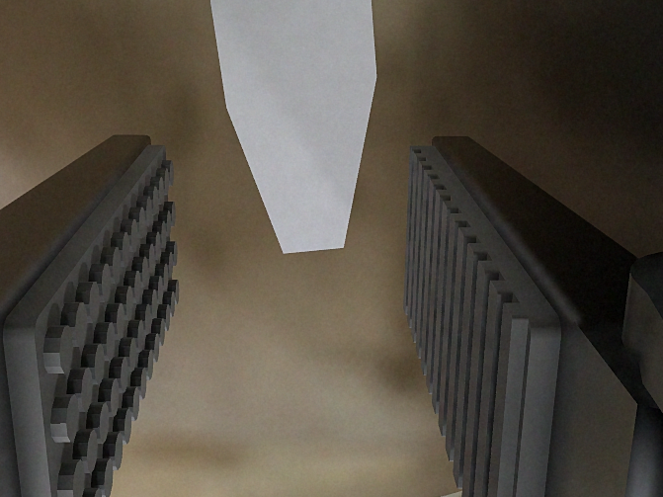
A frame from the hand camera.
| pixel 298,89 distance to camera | 10.3 centimetres. |
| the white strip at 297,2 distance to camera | 10.0 centimetres. |
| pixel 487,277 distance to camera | 6.2 centimetres. |
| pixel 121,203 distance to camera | 7.7 centimetres. |
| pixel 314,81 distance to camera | 10.3 centimetres. |
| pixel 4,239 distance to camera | 6.4 centimetres. |
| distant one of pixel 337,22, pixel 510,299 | Pixel 337,22. |
